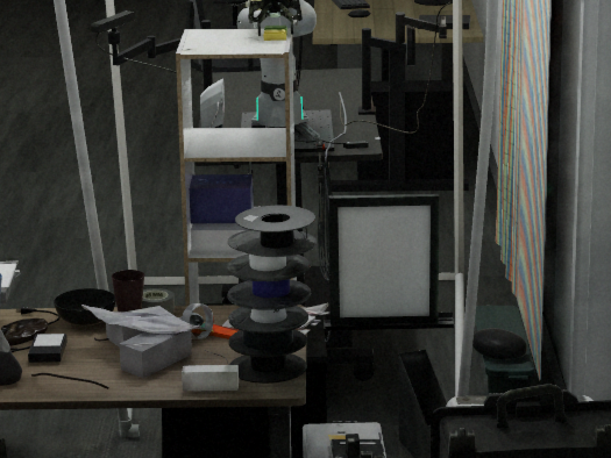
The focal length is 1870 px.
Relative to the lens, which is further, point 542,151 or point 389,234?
point 542,151

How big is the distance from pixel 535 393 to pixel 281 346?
65.9 centimetres

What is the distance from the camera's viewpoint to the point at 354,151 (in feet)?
19.659

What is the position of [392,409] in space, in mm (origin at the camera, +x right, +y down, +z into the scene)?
(292, 605, 6266)

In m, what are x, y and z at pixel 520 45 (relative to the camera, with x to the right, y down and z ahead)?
(0.755, -0.643, 6.584)

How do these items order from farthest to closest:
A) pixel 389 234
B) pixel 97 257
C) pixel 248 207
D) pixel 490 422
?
pixel 97 257 → pixel 248 207 → pixel 490 422 → pixel 389 234

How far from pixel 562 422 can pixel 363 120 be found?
1825 millimetres

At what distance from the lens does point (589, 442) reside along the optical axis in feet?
15.381

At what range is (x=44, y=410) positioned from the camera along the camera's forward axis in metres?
6.304

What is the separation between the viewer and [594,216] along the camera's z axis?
5.737 meters

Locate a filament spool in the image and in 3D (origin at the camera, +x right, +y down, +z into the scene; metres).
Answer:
(267, 315), at (-0.096, 0.218, 4.705)

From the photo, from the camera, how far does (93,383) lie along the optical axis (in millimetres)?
4654

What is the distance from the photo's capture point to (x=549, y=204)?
6.537 m

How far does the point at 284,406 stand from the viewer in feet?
15.139

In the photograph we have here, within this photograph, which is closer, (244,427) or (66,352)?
(66,352)

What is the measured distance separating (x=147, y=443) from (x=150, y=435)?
0.062 metres

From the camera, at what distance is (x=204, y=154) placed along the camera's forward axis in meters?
5.284

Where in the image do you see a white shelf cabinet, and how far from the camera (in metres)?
(196,41), 5.297 metres

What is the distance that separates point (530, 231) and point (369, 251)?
196.5 centimetres
